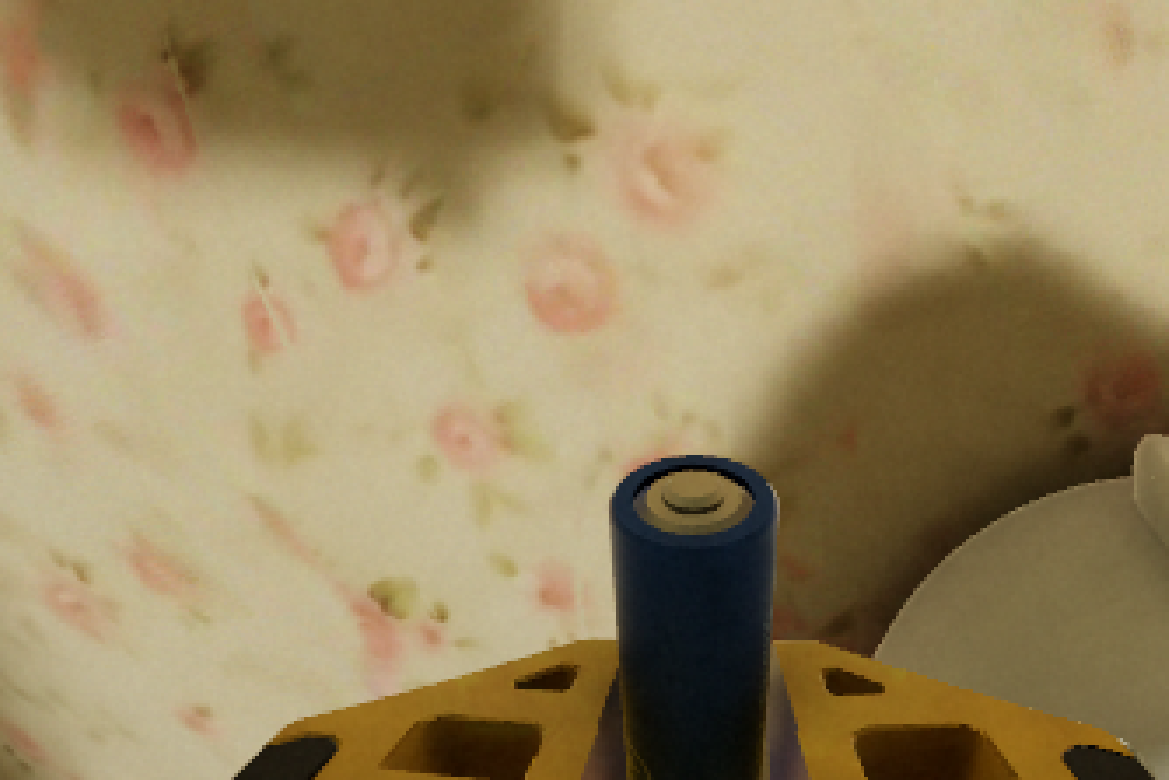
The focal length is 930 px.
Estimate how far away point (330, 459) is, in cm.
17.9
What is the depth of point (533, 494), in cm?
17.9
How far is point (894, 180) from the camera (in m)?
0.156
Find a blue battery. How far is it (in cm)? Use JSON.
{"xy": [712, 578], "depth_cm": 7.0}
